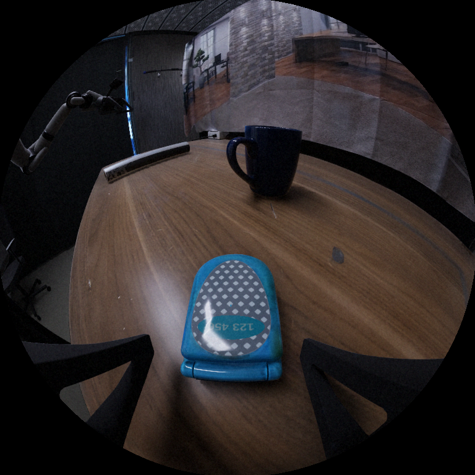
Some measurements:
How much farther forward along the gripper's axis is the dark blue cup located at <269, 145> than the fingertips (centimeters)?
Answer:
About 12.4 centimeters.
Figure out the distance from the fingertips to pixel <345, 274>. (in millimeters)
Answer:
About 128 millimeters.
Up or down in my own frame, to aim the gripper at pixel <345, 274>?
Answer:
Up.
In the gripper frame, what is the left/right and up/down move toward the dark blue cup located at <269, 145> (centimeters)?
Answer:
4.7 centimeters right / 16.8 centimeters up.
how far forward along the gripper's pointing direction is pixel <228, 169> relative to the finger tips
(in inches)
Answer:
About 11.7 inches.
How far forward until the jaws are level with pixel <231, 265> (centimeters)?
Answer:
About 3.8 centimeters.
